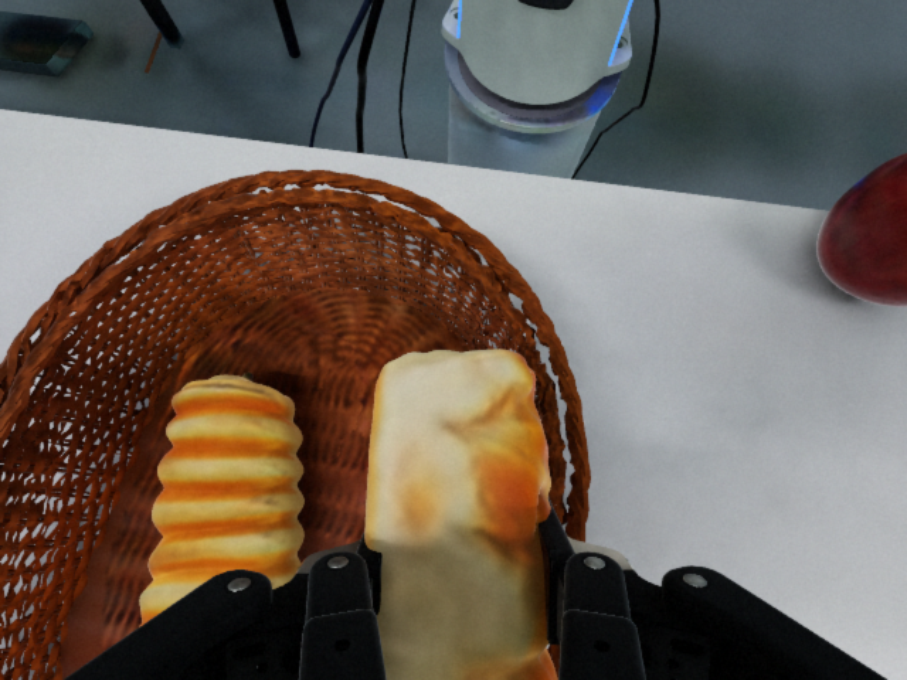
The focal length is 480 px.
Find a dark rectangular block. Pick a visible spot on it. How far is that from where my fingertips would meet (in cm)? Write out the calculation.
Where the fingertips would meet: pixel (462, 523), depth ≈ 14.7 cm
Dark rectangular block: pixel (23, 54), depth ≈ 119.2 cm
Ahead = object depth − fingertip depth = 119.2 − 14.7 = 104.5 cm
Right of the fingertips ≈ -107.9 cm
Down from the fingertips ≈ -77.1 cm
Distance = √(ahead² + right² + down²) = √(104.5² + (-107.9)² + (-77.1)²) = 168.8 cm
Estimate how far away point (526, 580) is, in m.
0.112
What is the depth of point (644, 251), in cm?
29.2
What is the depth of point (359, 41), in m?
1.285
